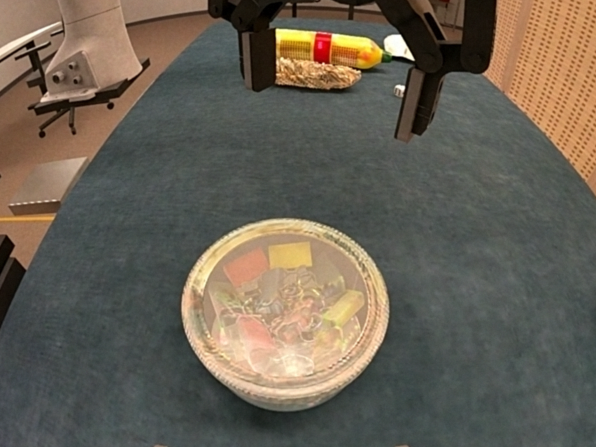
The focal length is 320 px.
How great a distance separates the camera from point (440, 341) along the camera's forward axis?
0.196m

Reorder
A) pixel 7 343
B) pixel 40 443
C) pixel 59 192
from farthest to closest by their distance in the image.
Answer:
pixel 59 192 → pixel 7 343 → pixel 40 443

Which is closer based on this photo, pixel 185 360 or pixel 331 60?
pixel 185 360

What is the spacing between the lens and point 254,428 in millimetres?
156

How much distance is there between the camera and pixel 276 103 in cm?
41.9

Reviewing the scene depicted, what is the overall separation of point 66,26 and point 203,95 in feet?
1.001

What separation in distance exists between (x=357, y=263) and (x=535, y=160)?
0.384m

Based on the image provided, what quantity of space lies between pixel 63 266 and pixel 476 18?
32.2 centimetres

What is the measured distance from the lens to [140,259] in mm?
234

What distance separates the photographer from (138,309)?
204 millimetres

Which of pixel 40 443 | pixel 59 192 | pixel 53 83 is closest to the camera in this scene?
pixel 40 443

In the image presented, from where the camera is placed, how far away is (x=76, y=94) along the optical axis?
44.6 centimetres

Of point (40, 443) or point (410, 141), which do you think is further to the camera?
point (410, 141)

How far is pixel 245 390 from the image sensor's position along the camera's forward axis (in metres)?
0.123

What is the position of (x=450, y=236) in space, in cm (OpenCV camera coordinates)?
(13.6, 1.1, 26.2)

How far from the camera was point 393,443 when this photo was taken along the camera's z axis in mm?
150

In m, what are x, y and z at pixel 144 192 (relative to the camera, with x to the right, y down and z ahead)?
(-0.151, -0.032, 0.290)

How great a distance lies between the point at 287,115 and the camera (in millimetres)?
395

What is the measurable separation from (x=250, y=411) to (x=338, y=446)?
0.056m

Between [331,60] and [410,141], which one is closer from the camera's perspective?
[410,141]

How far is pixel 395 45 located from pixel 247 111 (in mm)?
419

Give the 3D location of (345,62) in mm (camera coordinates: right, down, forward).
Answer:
(88, -287, 519)

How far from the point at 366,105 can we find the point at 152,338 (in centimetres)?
39.0
